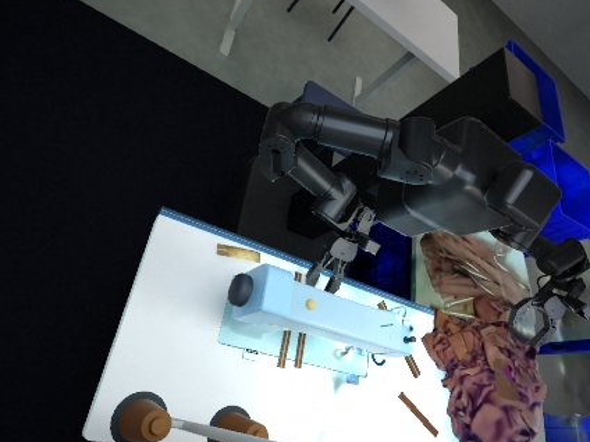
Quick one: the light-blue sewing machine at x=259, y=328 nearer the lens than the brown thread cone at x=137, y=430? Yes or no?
no
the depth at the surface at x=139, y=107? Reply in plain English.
Estimated at 1.89 m.
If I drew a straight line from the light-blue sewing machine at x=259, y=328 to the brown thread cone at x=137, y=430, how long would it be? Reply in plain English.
My estimate is 0.42 m.
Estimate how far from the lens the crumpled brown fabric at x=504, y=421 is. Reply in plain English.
Depth: 1.26 m.
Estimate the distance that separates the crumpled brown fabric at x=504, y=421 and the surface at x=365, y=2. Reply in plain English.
That's roughly 1.78 m.
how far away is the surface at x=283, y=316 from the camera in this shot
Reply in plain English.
Somewhere near 0.80 m.
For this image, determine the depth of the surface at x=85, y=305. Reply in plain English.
About 1.51 m from the camera.
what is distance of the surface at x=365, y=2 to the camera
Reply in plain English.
1.82 m or so.
